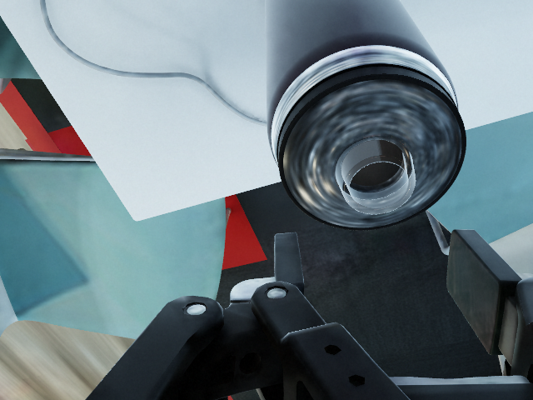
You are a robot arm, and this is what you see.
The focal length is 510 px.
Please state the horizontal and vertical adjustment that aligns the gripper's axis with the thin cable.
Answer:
12.4 cm to the left and 3.3 cm up.
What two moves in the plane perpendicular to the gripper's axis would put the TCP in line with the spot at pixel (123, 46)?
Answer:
14.6 cm to the left and 5.1 cm up.
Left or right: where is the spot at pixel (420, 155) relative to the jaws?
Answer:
Right.
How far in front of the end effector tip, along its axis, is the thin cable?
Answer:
23.5 cm.
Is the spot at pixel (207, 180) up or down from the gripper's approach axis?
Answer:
Down.
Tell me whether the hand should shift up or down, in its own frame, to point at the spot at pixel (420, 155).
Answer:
Up.
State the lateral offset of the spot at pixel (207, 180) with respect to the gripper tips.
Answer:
8.9 cm to the left.
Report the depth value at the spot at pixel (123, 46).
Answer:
40.8 cm.
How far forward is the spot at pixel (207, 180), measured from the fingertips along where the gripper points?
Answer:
31.4 cm.
